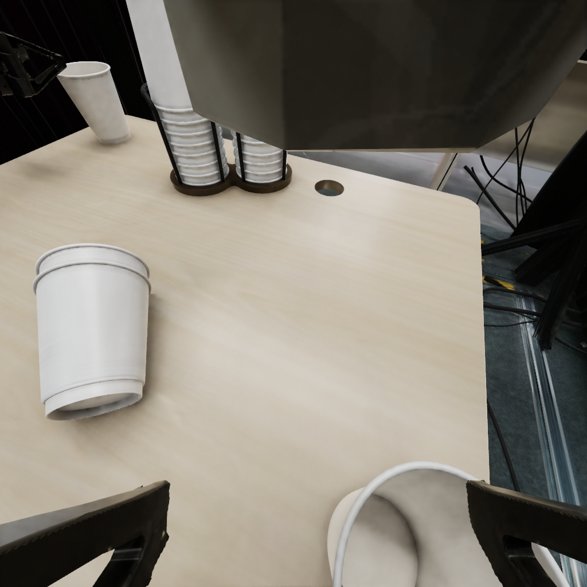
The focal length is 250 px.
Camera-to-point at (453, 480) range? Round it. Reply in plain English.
It's 12 centimeters away.
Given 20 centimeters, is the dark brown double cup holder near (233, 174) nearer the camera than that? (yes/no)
no
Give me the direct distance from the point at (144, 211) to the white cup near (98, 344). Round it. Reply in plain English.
It's about 27 centimeters.
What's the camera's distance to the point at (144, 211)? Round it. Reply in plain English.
Its depth is about 38 centimeters.
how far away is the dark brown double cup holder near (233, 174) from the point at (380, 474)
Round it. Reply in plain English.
Approximately 45 centimeters.
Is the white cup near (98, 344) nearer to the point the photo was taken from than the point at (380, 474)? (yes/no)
no
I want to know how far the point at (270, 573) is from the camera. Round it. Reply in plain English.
Maybe 17 centimeters.
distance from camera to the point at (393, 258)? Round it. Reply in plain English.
The point at (393, 258) sits about 34 centimeters away.
